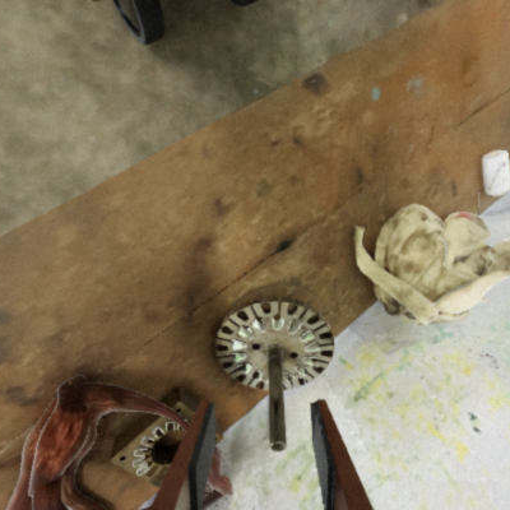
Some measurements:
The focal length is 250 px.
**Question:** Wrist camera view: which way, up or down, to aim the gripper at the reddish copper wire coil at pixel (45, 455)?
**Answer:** Down

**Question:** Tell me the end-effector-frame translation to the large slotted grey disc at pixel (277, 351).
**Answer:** 1.4 cm to the right, 3.7 cm down, 13.9 cm forward

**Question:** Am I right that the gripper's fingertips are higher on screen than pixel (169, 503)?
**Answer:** Yes

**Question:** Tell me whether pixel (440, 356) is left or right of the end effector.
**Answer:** Right

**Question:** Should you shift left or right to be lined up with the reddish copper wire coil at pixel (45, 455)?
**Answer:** Left

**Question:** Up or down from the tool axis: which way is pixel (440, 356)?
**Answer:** Down

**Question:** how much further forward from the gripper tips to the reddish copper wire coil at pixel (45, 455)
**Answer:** 6.8 cm

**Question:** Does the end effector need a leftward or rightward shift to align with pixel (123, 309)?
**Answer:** Left

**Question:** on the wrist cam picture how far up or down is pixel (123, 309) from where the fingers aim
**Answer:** 2.0 cm up

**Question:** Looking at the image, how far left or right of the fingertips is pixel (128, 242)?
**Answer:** 13.1 cm to the left

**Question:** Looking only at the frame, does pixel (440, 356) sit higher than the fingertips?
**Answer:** Yes

